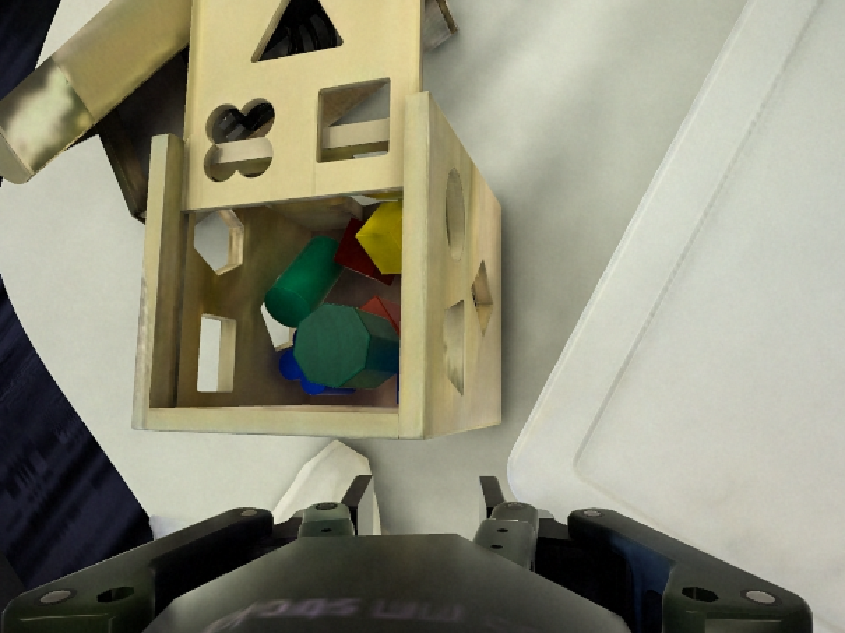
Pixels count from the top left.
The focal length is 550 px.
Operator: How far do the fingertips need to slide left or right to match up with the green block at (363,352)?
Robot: Left 31 millimeters.
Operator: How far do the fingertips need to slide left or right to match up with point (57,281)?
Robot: Left 321 millimeters.
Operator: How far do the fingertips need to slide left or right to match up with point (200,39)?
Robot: Left 116 millimeters.
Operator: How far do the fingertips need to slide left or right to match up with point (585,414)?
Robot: Right 59 millimeters.
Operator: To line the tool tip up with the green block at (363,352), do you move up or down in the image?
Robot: Up.
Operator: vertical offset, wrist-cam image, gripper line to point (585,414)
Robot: Up 29 millimeters.
